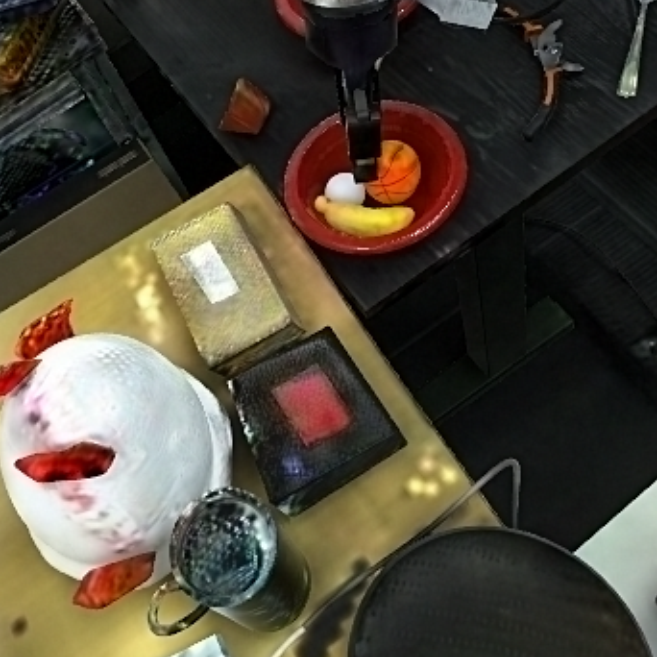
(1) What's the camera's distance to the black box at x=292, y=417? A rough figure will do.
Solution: Estimated at 71cm.
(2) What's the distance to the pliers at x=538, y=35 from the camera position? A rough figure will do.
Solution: 93cm or so.
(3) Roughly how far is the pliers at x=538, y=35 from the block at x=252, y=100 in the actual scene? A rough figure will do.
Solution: Looks like 31cm.
